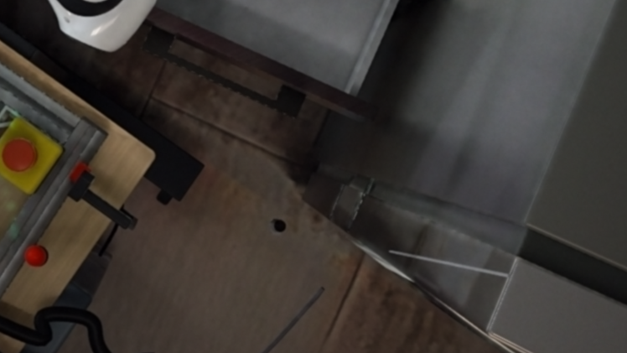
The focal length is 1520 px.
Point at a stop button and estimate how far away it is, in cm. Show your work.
Pixel: (30, 168)
Opposite edges: (0, 138), (50, 173)
Apparent size = sqrt((50 - 0)^2 + (173 - 138)^2) = 61 px
Physical size: about 7.6 cm
Depth = focal length * physical size / apparent size = 1520 * 7.6 / 61 = 189.4 cm
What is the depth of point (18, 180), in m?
1.806
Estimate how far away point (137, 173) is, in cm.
189.1
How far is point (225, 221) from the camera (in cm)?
270.4
